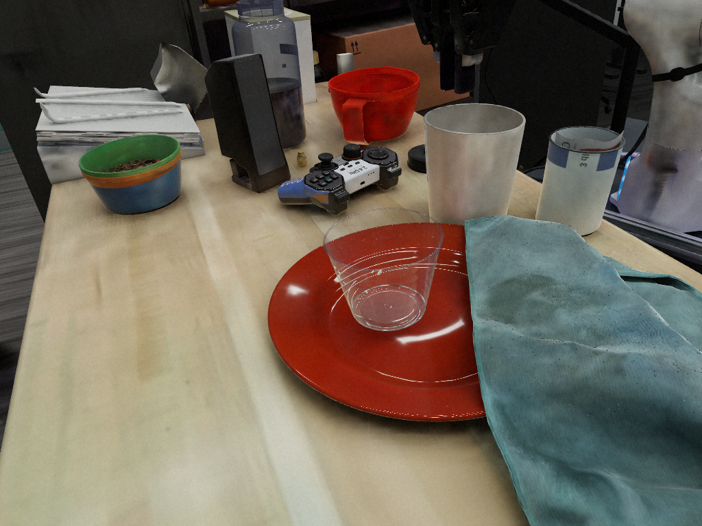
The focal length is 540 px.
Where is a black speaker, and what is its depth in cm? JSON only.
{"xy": [262, 152], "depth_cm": 67.7}
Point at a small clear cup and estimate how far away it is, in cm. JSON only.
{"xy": [362, 260], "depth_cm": 46.2}
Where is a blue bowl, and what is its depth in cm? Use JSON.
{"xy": [135, 198], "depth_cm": 64.8}
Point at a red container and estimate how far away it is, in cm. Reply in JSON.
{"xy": [376, 92], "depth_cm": 89.6}
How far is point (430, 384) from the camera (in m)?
0.395
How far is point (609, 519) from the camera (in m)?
0.275
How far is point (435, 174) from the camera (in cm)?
54.1
